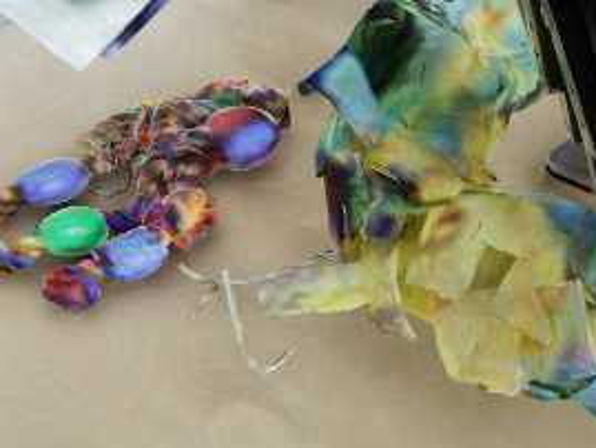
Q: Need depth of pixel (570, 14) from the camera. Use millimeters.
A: Roughly 207mm
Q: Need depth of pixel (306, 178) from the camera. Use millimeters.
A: Roughly 447mm
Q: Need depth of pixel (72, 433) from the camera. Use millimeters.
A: Roughly 309mm
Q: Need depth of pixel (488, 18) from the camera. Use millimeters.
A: Roughly 354mm
